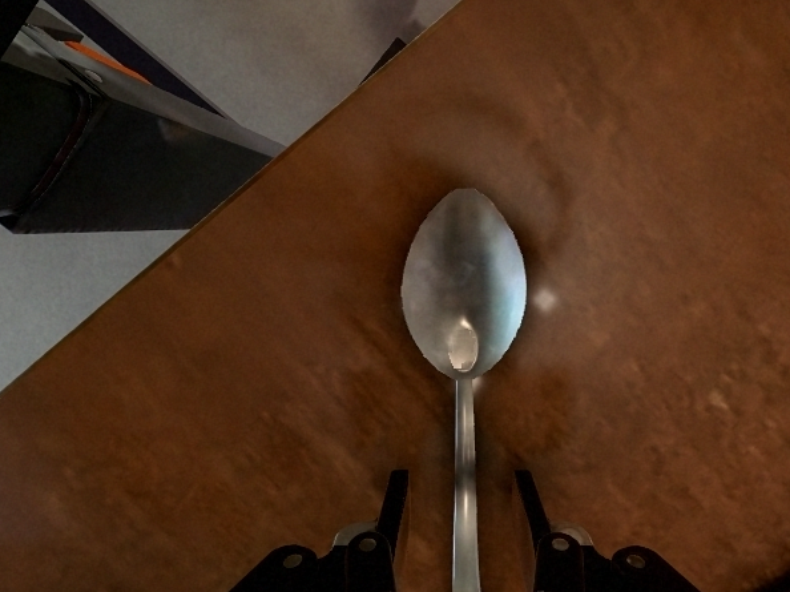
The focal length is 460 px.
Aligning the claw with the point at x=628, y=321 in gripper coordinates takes 2.4 inches to the right and 2.5 inches up.
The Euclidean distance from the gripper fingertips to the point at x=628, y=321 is 3.5 inches.
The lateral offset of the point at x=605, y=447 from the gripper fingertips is 2.2 inches to the right.
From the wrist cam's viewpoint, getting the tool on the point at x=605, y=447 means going up.
